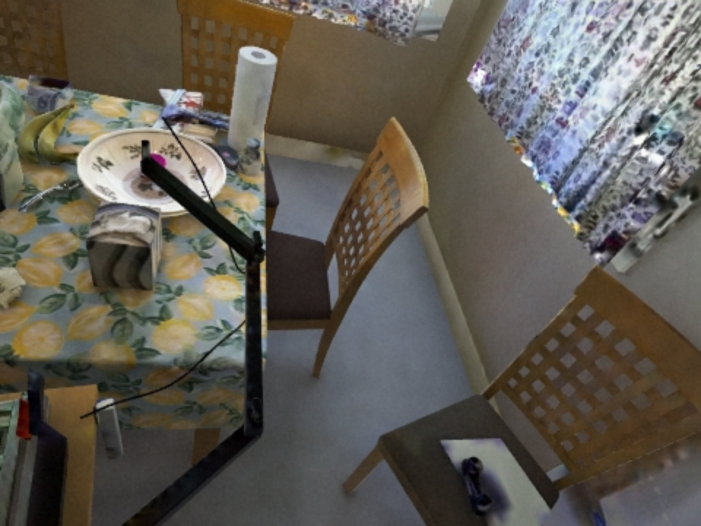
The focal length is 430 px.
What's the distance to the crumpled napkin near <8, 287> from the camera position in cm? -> 77.8 cm
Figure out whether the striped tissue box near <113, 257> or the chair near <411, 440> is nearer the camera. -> the striped tissue box
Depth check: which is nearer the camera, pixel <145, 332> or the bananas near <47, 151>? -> pixel <145, 332>
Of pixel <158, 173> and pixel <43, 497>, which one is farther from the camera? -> pixel <158, 173>
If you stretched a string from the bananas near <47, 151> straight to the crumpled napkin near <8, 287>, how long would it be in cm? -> 42.1 cm
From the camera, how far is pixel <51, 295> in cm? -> 82.8 cm
